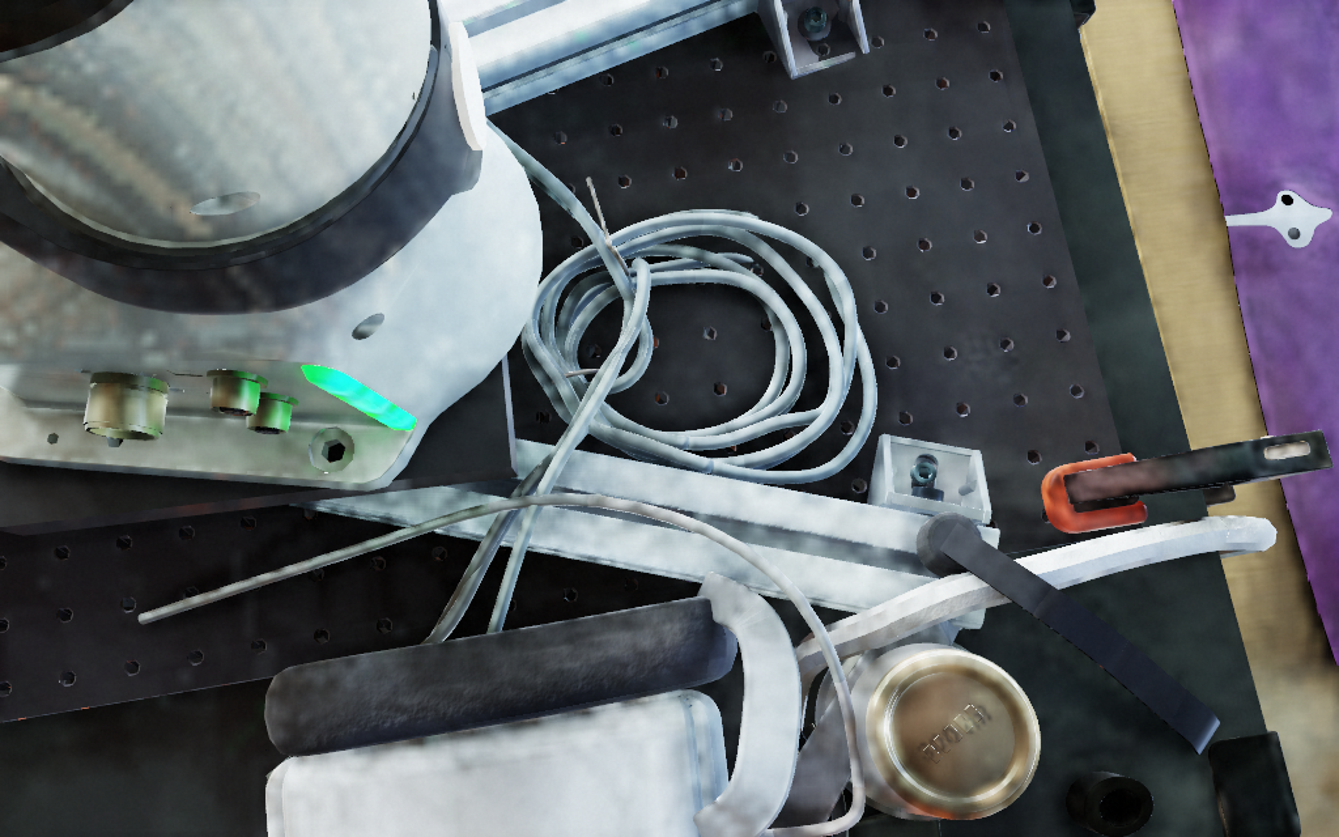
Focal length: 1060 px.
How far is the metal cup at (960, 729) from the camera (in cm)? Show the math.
True span ~ 6.2 cm
Endpoints: (856, 743), (1036, 719)
Span in pixels = sqrt((1036 - 856)**2 + (743 - 719)**2) = 182 px
Depth = focal length * true span / span in pixels = 1060 * 6.2 / 182 = 36.1 cm
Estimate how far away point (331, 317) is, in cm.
30.1
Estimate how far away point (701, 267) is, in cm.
46.5
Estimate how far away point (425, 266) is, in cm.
31.7
